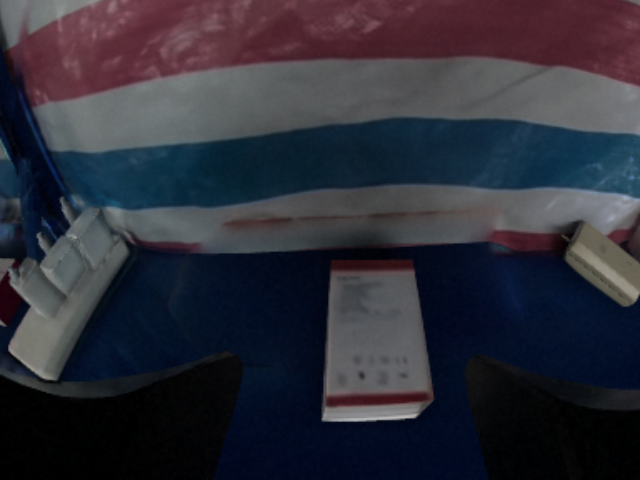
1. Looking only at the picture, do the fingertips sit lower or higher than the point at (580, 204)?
lower
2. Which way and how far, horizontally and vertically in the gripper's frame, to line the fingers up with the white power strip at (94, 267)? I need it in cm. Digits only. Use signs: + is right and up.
[-28.3, -8.4]
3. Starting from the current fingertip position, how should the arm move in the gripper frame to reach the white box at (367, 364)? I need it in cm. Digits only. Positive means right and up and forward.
[0.8, -9.4, 6.3]
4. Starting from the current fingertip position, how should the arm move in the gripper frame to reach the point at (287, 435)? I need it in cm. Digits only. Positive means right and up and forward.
[-5.2, -14.9, 3.0]
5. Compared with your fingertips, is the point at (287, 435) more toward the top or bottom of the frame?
bottom
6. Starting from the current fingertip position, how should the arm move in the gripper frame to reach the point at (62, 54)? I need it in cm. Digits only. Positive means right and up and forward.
[-25.0, 13.1, 15.2]
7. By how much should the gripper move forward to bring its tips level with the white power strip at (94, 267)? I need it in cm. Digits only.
14.2
